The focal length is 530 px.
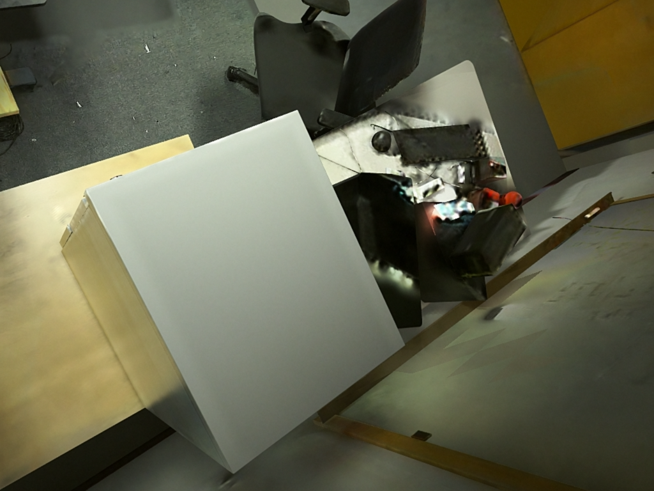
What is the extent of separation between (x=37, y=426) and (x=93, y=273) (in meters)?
0.491

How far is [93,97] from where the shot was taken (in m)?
2.259

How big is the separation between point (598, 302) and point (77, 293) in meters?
1.462

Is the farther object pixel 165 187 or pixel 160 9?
pixel 160 9

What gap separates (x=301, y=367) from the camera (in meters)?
0.871

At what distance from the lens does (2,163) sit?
2061 mm

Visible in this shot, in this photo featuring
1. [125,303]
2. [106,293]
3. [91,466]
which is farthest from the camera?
[91,466]

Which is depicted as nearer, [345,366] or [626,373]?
[345,366]

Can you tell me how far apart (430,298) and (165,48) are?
5.427ft

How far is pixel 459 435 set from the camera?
1.233 m

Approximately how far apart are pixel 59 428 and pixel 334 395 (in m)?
0.787

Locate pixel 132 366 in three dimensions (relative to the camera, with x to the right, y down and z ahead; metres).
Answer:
(-0.440, 0.272, 1.192)

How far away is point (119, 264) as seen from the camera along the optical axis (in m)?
0.785

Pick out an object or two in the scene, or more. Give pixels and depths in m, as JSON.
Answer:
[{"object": "keyboard", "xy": [454, 140], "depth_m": 2.264}, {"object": "black box", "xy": [489, 245], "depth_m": 1.638}]

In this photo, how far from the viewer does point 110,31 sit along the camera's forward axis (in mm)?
2328

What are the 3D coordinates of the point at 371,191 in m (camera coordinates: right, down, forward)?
(0.133, -0.162, 1.583)

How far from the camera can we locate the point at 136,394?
1.372 meters

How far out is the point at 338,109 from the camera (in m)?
2.274
